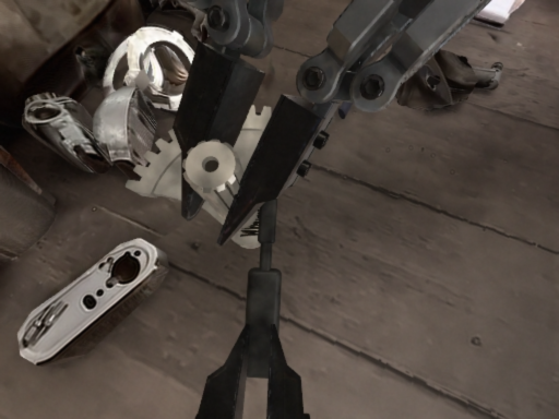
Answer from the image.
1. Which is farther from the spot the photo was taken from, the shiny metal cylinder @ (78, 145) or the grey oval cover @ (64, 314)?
the shiny metal cylinder
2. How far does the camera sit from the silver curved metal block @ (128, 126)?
0.291 metres
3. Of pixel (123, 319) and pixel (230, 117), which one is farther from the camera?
pixel (123, 319)
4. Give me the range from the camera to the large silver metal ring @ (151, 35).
0.330 metres
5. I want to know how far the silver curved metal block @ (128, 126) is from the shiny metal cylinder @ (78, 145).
0.055 metres
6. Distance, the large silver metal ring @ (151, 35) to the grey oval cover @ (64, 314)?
0.321 metres
